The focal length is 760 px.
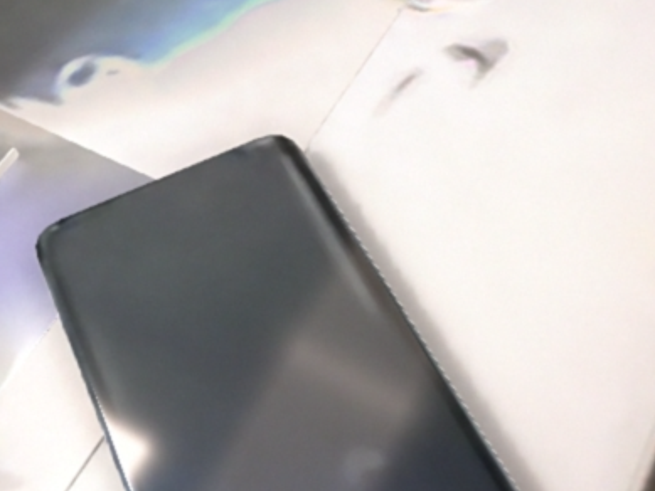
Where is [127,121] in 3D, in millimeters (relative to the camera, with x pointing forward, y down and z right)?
(228, -37, -60)

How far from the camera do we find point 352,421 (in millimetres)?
165

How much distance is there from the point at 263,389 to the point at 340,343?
21mm

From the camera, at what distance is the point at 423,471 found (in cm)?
15.9

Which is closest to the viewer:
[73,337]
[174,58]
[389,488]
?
[389,488]

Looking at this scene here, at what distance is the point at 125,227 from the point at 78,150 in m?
0.041

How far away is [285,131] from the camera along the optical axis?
223 mm

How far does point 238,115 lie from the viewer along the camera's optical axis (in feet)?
0.746

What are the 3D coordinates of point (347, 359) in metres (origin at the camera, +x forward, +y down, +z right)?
(0.173, 0.026, 0.005)

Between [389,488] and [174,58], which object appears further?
[174,58]

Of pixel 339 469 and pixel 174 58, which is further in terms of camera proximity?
pixel 174 58

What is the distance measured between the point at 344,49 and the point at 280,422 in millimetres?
125

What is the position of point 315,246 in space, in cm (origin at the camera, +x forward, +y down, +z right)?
(18.9, 0.0, -0.3)

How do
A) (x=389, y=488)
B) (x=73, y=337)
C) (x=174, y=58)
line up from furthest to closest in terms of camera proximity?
1. (x=174, y=58)
2. (x=73, y=337)
3. (x=389, y=488)

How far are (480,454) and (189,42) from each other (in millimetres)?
156

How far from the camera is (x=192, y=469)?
16.0 cm

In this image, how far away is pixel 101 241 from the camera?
192 mm

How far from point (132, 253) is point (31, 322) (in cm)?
3.3

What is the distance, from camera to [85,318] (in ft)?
0.593

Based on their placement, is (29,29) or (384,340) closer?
(384,340)

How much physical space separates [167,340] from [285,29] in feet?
0.379

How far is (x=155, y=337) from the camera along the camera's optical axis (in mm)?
178

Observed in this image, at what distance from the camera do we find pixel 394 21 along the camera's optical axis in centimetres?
24.7
